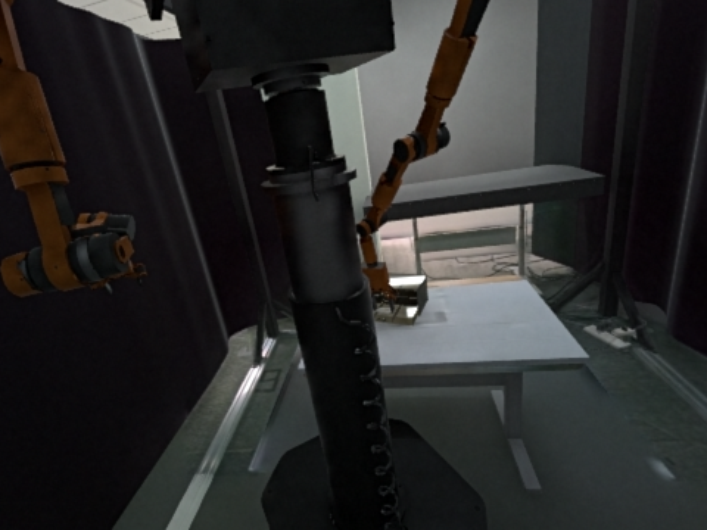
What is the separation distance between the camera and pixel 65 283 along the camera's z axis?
46.7cm

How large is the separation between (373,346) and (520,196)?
6.361ft

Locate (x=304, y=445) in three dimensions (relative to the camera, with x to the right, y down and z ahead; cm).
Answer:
(-14.8, 53.6, 109.8)

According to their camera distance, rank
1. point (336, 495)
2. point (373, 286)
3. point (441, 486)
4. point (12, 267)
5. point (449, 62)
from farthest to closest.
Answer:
1. point (373, 286)
2. point (441, 486)
3. point (336, 495)
4. point (449, 62)
5. point (12, 267)

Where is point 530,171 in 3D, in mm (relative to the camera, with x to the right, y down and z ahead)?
(1208, -642, 2663)

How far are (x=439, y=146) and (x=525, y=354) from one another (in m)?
0.609

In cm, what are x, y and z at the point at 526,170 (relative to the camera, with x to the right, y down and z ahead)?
(121.1, -67.1, 273.5)

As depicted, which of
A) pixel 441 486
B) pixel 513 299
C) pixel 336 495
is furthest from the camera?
pixel 513 299

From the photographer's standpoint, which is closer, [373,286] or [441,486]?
[441,486]

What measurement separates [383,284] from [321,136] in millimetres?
714

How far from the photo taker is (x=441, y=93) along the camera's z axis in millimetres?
800

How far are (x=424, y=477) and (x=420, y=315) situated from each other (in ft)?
1.697

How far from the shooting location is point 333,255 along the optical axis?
62.2cm

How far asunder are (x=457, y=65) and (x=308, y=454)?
1045mm

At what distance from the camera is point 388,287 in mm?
1242

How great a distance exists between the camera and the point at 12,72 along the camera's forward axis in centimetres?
42.5

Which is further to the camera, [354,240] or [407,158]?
[407,158]

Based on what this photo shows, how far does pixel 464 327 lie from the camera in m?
1.224

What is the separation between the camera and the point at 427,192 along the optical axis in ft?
8.349

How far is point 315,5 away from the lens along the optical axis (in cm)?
48.8

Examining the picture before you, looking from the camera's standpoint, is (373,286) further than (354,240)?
Yes

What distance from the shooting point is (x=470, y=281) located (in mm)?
1569

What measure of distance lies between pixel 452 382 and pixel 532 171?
6.001 feet
